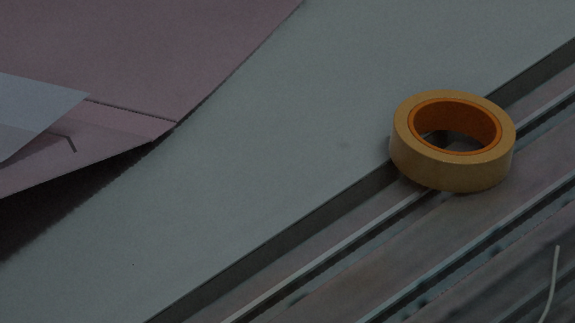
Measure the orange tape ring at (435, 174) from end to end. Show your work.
True size ≈ 3.8 cm
Edges: (391, 129), (512, 152)
Size in pixels = √((512 − 391)² + (152 − 129)²) = 123 px
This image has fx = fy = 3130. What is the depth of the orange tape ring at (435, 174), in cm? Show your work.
Distance from the camera = focal length × true size / size in pixels = 3130 × 3.8 / 123 = 96.7 cm
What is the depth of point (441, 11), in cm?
104.9
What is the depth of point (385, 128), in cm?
98.5
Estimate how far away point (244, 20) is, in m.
1.038
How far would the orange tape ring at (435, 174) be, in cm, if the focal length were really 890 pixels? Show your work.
Distance from the camera = focal length × true size / size in pixels = 890 × 3.8 / 123 = 27.5 cm
